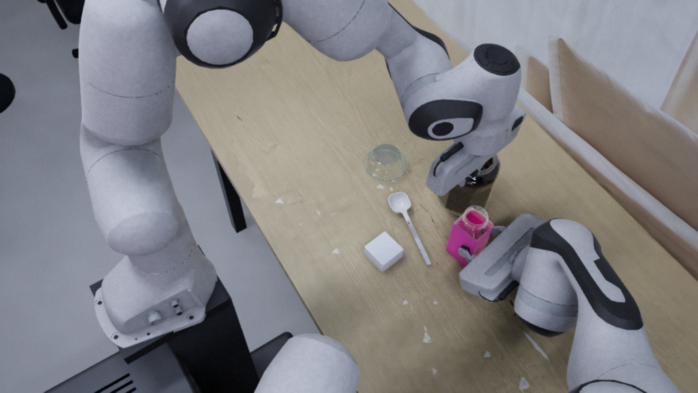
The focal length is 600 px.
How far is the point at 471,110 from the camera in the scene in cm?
87.3

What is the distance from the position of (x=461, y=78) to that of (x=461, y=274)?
1.218 ft

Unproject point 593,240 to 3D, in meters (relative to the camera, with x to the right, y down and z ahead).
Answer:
(0.361, 0.065, 0.880)

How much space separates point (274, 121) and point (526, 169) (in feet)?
1.918

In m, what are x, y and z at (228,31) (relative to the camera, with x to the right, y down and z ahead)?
(-0.120, -0.164, 0.594)

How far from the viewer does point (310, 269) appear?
1171 millimetres

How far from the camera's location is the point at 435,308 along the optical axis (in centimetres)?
112.5

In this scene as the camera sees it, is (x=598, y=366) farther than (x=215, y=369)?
No

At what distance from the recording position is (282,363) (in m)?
0.656

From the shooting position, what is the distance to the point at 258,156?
4.383ft

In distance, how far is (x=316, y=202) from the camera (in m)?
1.264

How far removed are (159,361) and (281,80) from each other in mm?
717

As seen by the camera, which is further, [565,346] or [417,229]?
[417,229]

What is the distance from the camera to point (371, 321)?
1.108 metres

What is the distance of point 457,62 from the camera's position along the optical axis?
152.2 centimetres

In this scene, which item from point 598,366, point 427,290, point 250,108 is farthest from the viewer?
point 250,108

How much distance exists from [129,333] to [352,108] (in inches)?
27.69

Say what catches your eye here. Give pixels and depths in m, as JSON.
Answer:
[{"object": "glass jar lid", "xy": [390, 162], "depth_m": 1.273}, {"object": "white spoon", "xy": [397, 205], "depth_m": 1.258}]
